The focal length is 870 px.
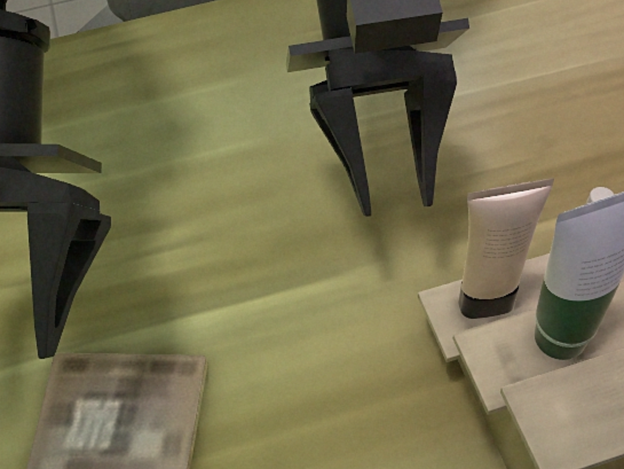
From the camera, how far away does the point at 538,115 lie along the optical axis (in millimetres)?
685

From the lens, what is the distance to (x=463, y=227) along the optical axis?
627 mm

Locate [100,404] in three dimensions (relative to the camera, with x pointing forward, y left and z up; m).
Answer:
(0.552, 0.134, -0.107)

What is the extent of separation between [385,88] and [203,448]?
24.9 centimetres

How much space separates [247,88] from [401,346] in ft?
0.873

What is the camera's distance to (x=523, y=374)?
0.472 m

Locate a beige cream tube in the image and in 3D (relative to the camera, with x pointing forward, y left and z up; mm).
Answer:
[515, 216], at (451, -106, 10)

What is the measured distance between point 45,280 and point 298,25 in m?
0.416

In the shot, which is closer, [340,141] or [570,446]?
[570,446]

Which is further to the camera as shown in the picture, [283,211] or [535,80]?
[535,80]

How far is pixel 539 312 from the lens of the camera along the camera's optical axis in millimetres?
453

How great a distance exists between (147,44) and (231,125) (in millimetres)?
126

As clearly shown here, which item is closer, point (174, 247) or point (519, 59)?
point (174, 247)

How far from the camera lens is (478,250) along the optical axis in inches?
18.75

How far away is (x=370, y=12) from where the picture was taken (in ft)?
1.358

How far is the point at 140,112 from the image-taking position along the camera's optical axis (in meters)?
0.709

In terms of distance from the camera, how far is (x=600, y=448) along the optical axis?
406mm

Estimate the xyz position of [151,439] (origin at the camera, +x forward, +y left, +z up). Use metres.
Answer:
(0.536, 0.098, -0.126)
